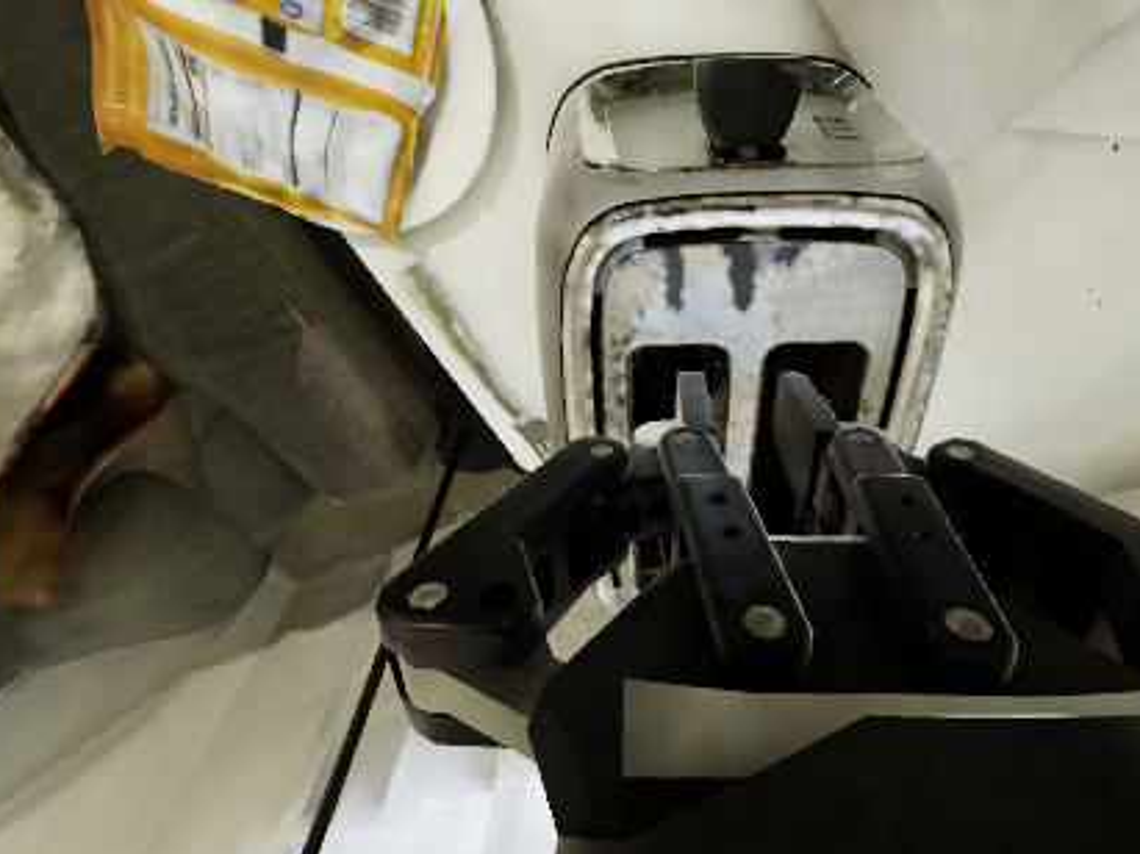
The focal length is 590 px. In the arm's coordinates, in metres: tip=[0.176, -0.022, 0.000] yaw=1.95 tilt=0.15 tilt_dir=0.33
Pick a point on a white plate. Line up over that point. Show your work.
White plate: at (461, 131)
Going straight down, the gripper lands at: (722, 336)
Offset right in the image ≈ -0.126 m
Offset up in the image ≈ 0.034 m
Image right, in the arm's axes = (cos(yaw), sin(yaw)) = (cos(1.95), sin(1.95)) = (-0.370, 0.929)
Image up, in the arm's axes = (-sin(yaw), cos(yaw)) = (-0.929, -0.370)
Move = offset right × image right + offset up × image up = -0.126 × (-0.370, 0.929) + 0.034 × (-0.929, -0.370) = (0.015, -0.130) m
New position = tip + move = (0.176, -0.022) + (0.015, -0.130) = (0.191, -0.152) m
Distance to move = √(0.015² + (-0.130)²) = 0.131 m
Already lined up (within 0.02 m)? 0.131 ≥ 0.02, so no
